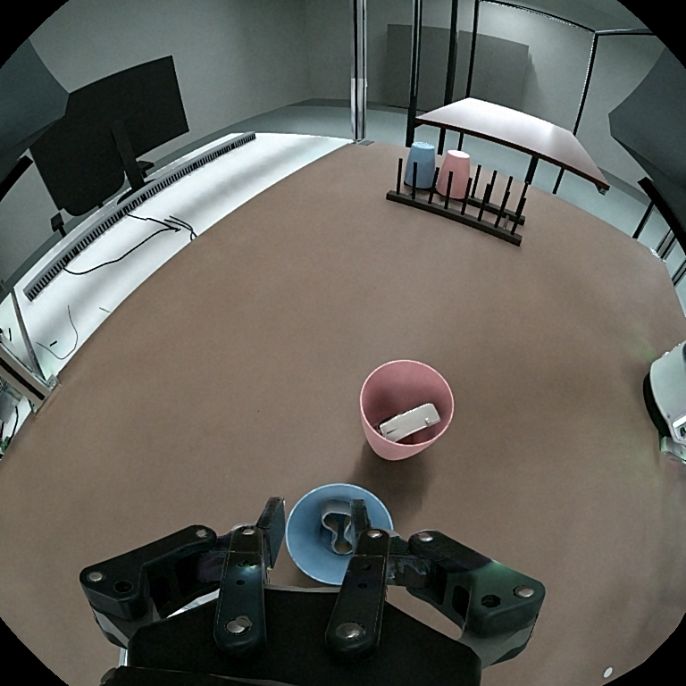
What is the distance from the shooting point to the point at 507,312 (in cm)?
44.0

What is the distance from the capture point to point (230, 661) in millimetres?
36

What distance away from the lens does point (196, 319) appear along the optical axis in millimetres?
447

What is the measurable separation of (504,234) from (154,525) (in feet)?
2.54

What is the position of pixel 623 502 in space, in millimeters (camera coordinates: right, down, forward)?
(385, 218, 244)

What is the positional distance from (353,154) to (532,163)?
3.266 feet

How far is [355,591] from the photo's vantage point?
0.197ft

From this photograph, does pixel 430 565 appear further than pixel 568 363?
No

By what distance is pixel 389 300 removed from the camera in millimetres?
457

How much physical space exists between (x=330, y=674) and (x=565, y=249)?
0.80m

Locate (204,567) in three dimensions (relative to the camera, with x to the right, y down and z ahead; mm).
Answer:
(-53, 86, 85)

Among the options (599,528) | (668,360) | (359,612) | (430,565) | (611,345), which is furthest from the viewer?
(611,345)

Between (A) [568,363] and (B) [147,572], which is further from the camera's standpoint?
(A) [568,363]

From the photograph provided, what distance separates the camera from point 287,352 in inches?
15.97

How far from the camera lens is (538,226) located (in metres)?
0.61

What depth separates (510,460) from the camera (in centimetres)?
30.5

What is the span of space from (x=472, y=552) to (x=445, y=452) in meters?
0.26
